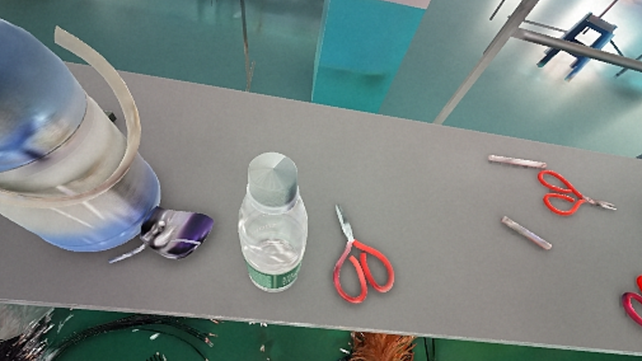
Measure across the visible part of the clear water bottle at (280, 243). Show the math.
True span ≈ 5.3 cm
Edges: (240, 243), (306, 243)
Apparent span = 306 − 240 = 66 px
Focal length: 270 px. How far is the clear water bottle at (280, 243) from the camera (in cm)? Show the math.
Depth = focal length × true span ÷ apparent span = 270 × 5.3 ÷ 66 = 21.7 cm
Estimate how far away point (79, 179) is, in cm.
22.0
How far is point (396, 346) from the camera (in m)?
0.653
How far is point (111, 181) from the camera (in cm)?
22.3
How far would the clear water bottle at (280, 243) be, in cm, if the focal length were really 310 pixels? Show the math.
Depth = focal length × true span ÷ apparent span = 310 × 5.3 ÷ 66 = 24.9 cm
